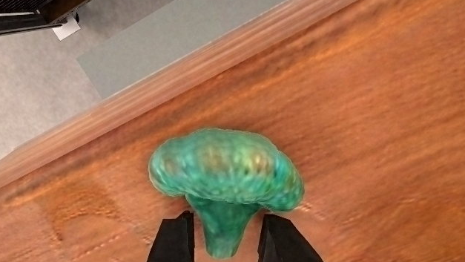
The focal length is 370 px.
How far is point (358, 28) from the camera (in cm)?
13.3
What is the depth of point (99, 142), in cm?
15.4
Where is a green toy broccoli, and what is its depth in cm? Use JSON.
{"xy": [208, 159], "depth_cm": 12.0}
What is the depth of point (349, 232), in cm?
17.2
